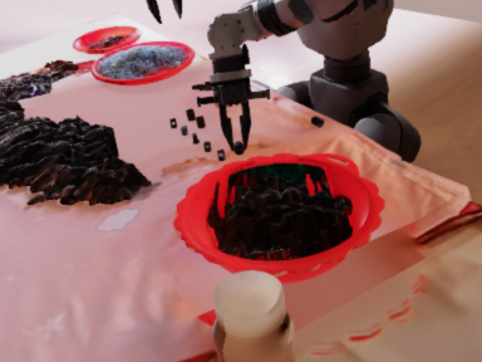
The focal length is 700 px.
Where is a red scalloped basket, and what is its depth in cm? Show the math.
Location: (195, 230)
Edges: (176, 218), (381, 218)
Size in the image = 381 - 176 = 205 px
Physical size ≈ 24.9 cm
Distance from the camera = focal length * physical size / size in the image = 700 * 24.9 / 205 = 85.0 cm
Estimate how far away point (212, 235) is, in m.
0.912
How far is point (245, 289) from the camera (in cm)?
69.0
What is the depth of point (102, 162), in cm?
111.7
